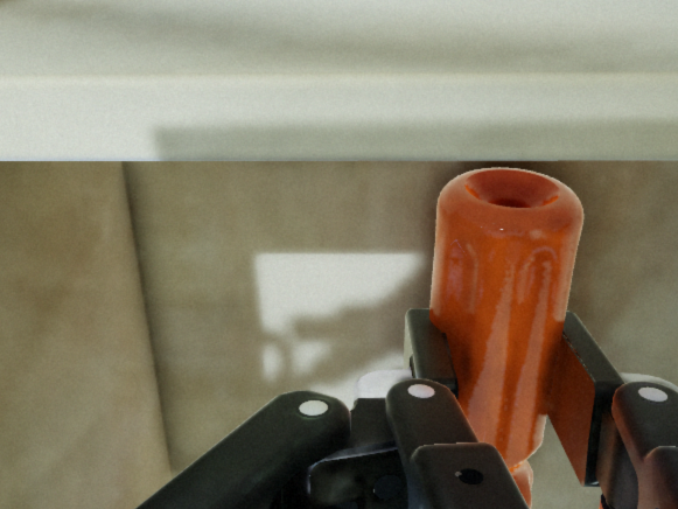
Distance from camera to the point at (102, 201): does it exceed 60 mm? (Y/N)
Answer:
Y
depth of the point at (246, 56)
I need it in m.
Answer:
0.07 m
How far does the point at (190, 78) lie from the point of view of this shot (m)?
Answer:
0.06 m
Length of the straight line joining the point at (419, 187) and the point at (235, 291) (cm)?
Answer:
5 cm
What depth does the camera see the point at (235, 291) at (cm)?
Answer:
18 cm
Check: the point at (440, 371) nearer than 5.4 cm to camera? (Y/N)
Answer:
N
